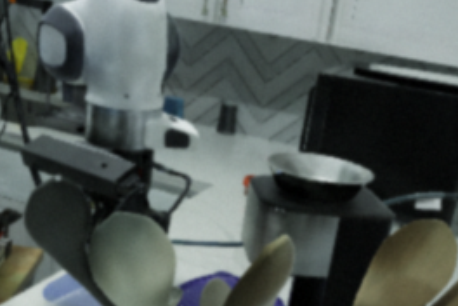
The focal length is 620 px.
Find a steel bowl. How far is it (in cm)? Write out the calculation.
Position in the image: (311, 181)
Opposite edges: (271, 170), (364, 186)
Span in the image = √((364 − 271)² + (186 − 170)²) = 94 px
Physical span ≈ 11.2 cm
Distance from the camera = focal length × physical span ÷ span in the image = 620 × 11.2 ÷ 94 = 73.9 cm
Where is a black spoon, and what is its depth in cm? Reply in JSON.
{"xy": [59, 225], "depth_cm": 45.0}
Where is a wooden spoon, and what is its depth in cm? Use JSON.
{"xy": [257, 298], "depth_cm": 42.3}
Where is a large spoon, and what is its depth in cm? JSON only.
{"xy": [129, 263], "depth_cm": 47.6}
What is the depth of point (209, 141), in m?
2.034
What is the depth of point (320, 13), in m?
1.704
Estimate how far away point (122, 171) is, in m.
0.631
